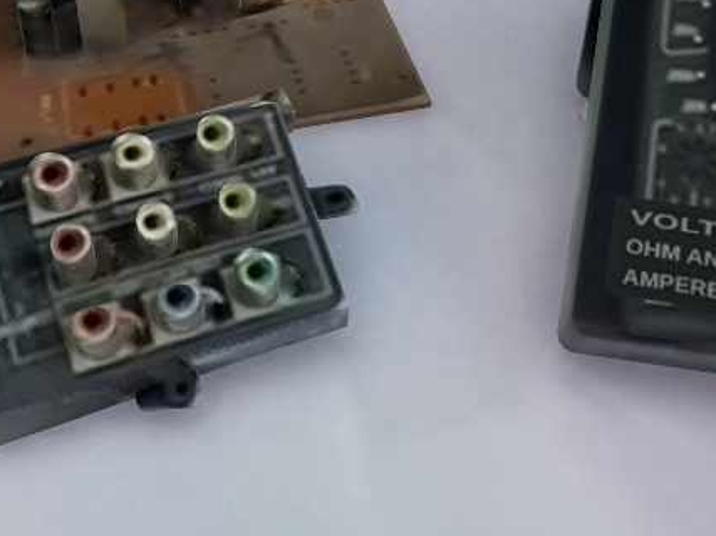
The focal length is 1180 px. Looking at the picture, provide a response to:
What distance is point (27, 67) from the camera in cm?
29.9

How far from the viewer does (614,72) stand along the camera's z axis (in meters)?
0.231

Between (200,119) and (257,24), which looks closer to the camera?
(200,119)

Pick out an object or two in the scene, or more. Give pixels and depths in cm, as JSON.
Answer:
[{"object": "black rca jack block", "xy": [94, 275], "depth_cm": 22.5}]

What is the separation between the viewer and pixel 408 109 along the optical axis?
292 mm

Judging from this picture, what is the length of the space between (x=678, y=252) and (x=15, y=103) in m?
0.164

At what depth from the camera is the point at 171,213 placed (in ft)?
0.733

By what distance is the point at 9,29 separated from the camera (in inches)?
12.21

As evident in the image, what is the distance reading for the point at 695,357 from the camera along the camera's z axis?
22.4 centimetres

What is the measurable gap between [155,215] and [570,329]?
0.270ft

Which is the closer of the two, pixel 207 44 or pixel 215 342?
pixel 215 342

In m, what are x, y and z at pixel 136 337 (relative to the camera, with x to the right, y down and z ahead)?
(-0.041, 0.013, 0.220)

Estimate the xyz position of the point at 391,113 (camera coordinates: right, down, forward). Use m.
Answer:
(0.008, -0.038, 0.291)

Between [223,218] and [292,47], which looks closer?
[223,218]

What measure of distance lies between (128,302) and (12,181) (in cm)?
3.6

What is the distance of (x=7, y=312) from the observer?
221mm

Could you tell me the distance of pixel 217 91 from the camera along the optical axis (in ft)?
0.963

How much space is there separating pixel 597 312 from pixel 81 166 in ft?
0.344
